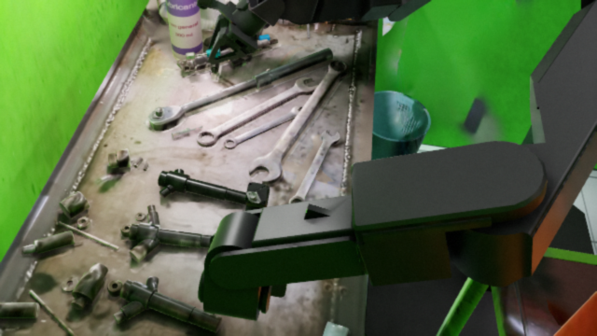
Prompt: How long would a straight line from the large silver wrench at pixel (272, 156) to the grey ratchet wrench at pixel (173, 112) be?
Response: Approximately 21.2 cm.

Prompt: The fuel injector at pixel (137, 231) closer than the grey ratchet wrench at pixel (173, 112)? Yes or no?
Response: Yes.

Prompt: Which one is closer up, the large silver wrench at pixel (272, 156) or the point at (534, 220)?
Response: The point at (534, 220).

Prompt: Of the two, the point at (333, 260) and the point at (83, 206), which one is farther back?
Response: The point at (83, 206).

